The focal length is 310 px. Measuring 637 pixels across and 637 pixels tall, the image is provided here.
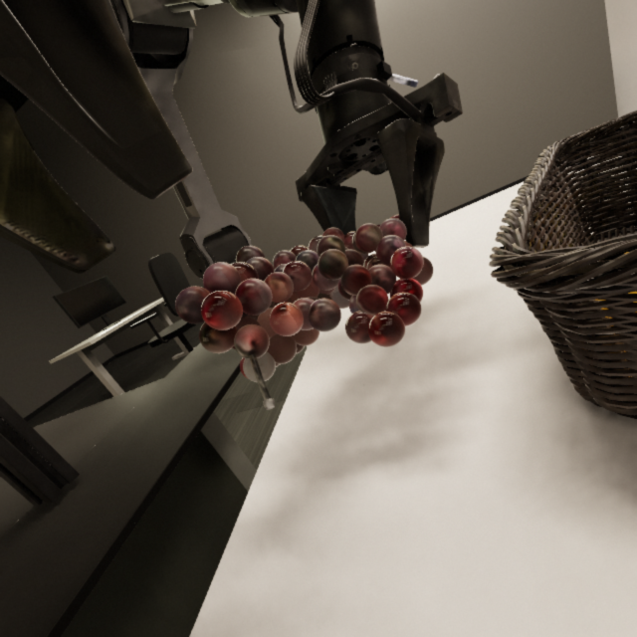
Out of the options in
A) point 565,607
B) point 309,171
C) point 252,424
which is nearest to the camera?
point 565,607

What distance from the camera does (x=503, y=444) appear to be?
0.160 meters

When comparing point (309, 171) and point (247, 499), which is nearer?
point (247, 499)

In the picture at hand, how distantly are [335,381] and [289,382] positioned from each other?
5.676 ft

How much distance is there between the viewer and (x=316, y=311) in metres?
0.165

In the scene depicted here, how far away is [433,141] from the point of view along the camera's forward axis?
0.668ft

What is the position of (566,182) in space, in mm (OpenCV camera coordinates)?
(230, -126, 283)

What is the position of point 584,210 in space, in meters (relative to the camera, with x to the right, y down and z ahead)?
(0.249, -0.101, 0.287)

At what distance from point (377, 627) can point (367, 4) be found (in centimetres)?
34.6

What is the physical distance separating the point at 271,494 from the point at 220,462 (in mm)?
296

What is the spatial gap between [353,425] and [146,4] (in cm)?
45.1

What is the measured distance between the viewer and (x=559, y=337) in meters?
0.142

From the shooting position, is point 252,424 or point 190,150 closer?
point 190,150

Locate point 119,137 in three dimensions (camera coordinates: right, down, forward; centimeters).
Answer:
(-5.8, -5.3, 8.9)

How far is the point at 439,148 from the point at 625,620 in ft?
0.787

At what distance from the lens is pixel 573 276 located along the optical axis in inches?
4.19

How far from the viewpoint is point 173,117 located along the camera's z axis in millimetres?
418

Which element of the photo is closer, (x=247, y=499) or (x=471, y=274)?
(x=247, y=499)

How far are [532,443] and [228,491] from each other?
429 mm

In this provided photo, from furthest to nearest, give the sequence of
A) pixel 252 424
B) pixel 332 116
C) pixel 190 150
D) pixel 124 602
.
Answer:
pixel 252 424 > pixel 190 150 > pixel 124 602 > pixel 332 116

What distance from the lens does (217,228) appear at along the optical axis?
479 millimetres

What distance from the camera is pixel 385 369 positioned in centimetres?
26.7

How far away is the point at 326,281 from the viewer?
191 millimetres
